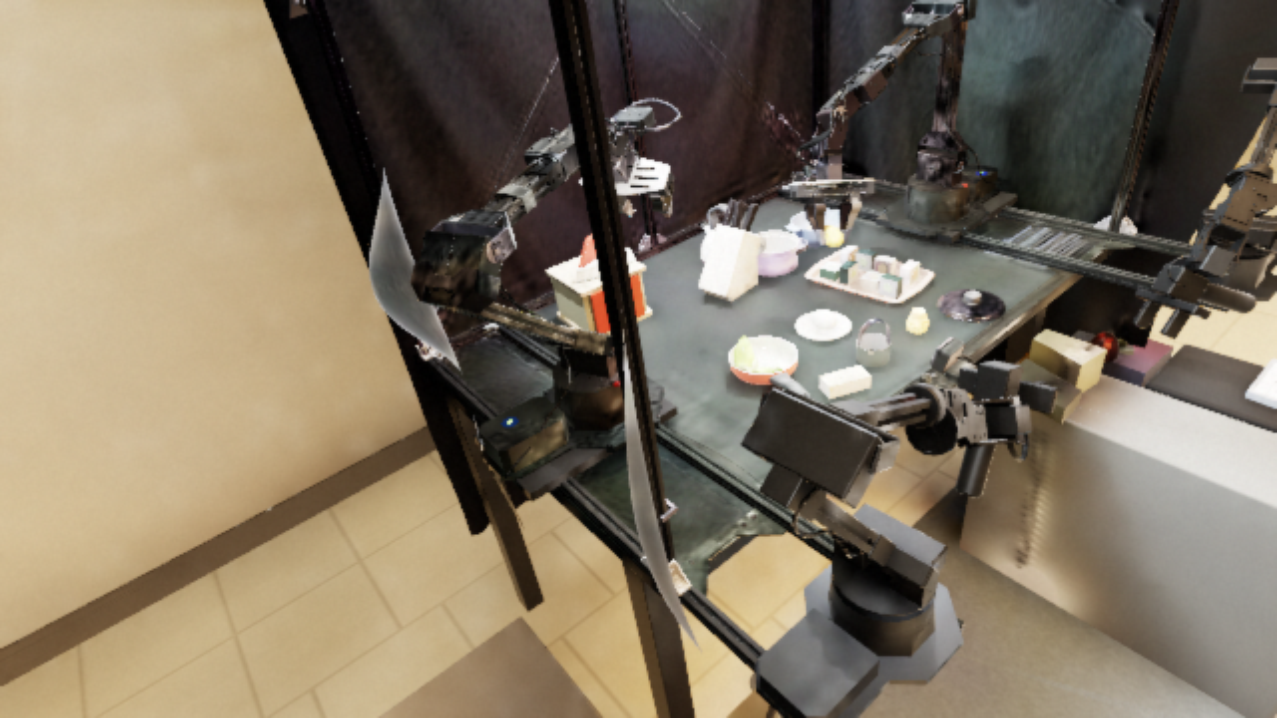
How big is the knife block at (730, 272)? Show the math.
True size ~ 14.1 cm
Opposite edges: (723, 298), (744, 229)
Apparent size = sqrt((744 - 723)**2 + (298 - 229)**2) = 72 px
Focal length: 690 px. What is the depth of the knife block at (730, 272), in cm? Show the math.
Depth = focal length * true size / apparent size = 690 * 14.1 / 72 = 135.1 cm
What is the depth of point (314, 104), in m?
1.097
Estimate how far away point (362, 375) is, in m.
2.113
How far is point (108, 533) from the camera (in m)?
1.828
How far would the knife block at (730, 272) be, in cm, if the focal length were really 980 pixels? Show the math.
Depth = focal length * true size / apparent size = 980 * 14.1 / 72 = 191.9 cm
